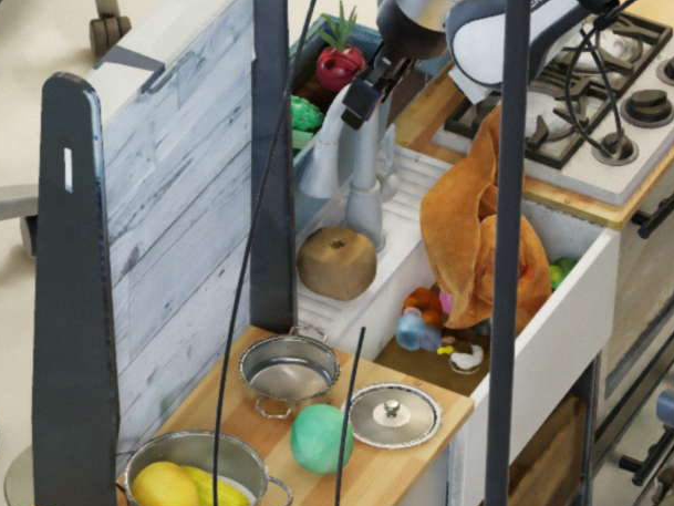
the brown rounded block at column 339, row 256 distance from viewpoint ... 4.38 m.
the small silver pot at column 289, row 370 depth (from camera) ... 4.33 m.
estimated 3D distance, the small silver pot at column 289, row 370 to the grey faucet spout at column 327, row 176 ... 0.19 m.
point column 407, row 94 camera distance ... 4.66 m.
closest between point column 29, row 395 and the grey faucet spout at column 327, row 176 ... The grey faucet spout at column 327, row 176.
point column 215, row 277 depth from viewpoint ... 4.27 m.
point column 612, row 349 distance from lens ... 4.75 m.
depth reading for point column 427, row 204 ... 4.50 m.
